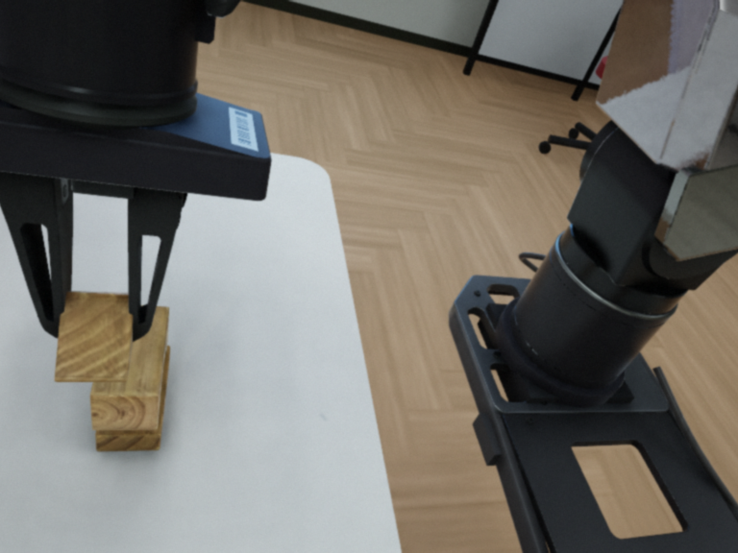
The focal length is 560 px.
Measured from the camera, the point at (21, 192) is 18.7 centimetres away.
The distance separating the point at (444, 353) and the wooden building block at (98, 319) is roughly 131.3 centimetres.
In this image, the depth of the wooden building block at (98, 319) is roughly 22.4 centimetres.
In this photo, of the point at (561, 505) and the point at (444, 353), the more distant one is the point at (444, 353).
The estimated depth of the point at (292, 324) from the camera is 39.4 centimetres.
